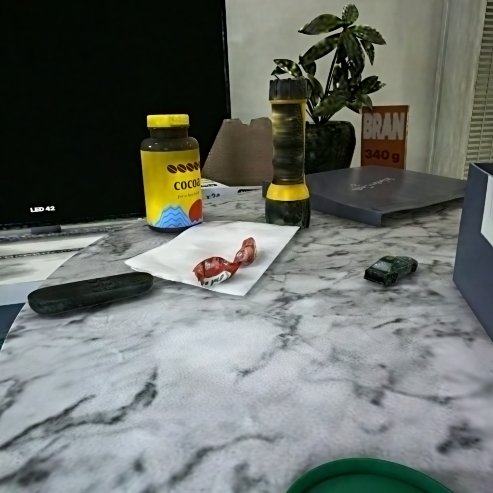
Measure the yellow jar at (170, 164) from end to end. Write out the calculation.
Physical size ≈ 14.2 cm
Endpoints: (168, 127), (174, 233)
Apparent size = sqrt((174 - 168)^2 + (233 - 127)^2) = 106 px
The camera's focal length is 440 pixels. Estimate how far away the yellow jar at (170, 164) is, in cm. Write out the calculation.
Depth = focal length * physical size / apparent size = 440 * 14.2 / 106 = 58.9 cm
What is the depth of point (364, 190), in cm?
74.9
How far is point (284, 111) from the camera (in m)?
0.566
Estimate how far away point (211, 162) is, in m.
1.077
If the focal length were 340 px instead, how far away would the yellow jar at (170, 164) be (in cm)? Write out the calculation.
Depth = focal length * physical size / apparent size = 340 * 14.2 / 106 = 45.5 cm
